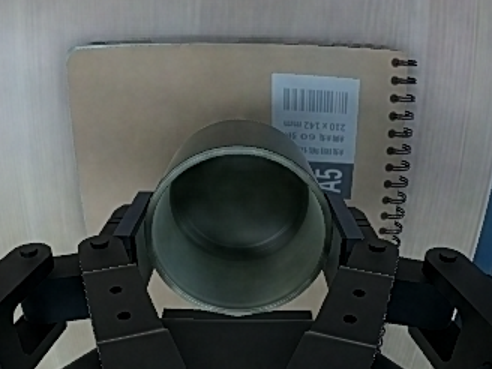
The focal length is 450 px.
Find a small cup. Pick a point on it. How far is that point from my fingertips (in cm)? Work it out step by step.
Where the fingertips would meet: at (239, 220), depth ≈ 15.6 cm
Small cup: at (230, 219), depth ≈ 16.8 cm
Ahead = object depth − fingertip depth = 16.8 − 15.6 = 1.2 cm
Right of the fingertips ≈ -0.3 cm
Down from the fingertips ≈ 0.0 cm
Distance = √(ahead² + right² + down²) = √(1.2² + (-0.3)² + 0.0²) = 1.2 cm
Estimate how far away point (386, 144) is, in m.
0.19
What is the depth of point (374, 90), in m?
0.18
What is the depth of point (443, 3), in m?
0.18
